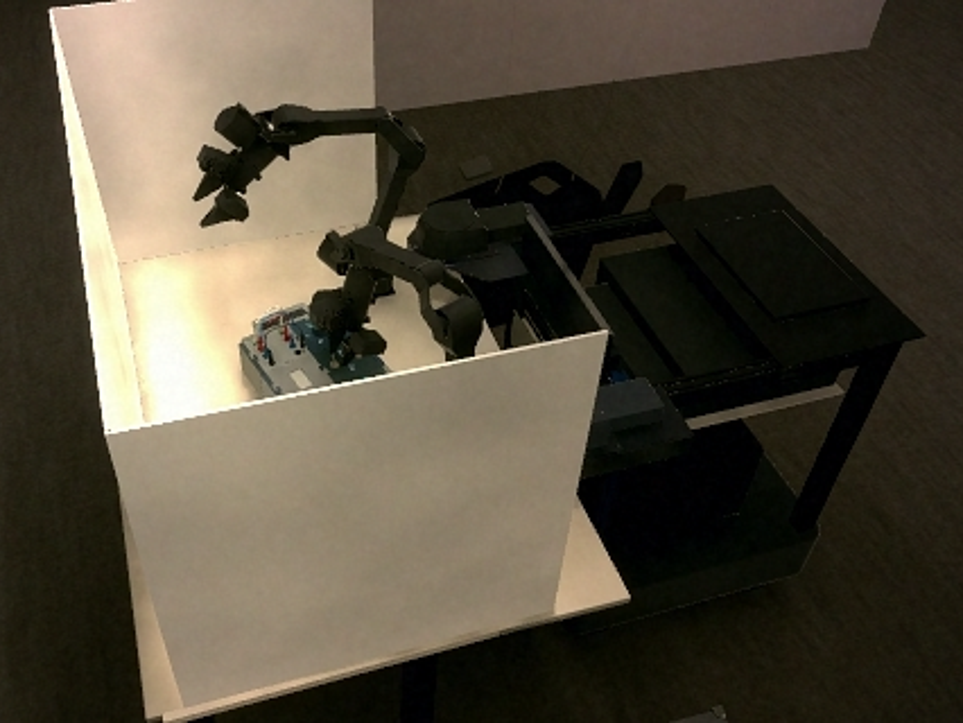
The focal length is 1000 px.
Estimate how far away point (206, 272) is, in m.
2.266
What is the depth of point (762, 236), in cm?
215.4
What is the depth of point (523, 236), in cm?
210.8
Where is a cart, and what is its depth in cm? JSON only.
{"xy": [722, 529], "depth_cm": 235.8}
